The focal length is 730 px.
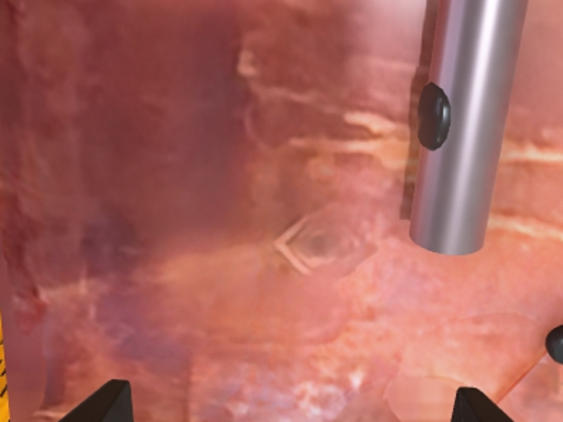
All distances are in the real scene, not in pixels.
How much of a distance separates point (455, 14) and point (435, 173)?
0.04 meters

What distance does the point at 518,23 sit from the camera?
18.5 cm

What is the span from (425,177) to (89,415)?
13.5 centimetres

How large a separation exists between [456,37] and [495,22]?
0.40 inches

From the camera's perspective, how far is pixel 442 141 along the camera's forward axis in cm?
19.8

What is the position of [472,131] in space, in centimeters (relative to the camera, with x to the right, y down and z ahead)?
(5.1, -2.1, 19.5)

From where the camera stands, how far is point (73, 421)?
9.3cm

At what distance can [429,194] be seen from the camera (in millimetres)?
207

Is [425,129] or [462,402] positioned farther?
[425,129]

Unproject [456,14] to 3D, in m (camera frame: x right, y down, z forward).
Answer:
(0.045, -0.050, 0.185)

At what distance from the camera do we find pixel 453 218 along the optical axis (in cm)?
20.6

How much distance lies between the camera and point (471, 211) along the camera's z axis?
8.07 inches

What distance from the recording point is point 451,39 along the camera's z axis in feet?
0.62

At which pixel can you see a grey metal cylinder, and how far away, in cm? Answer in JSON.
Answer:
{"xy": [482, 12], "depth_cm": 18.1}

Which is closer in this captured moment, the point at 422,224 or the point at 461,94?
the point at 461,94

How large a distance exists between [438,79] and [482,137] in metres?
0.02

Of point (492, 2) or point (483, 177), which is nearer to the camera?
point (492, 2)

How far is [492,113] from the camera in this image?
0.634ft
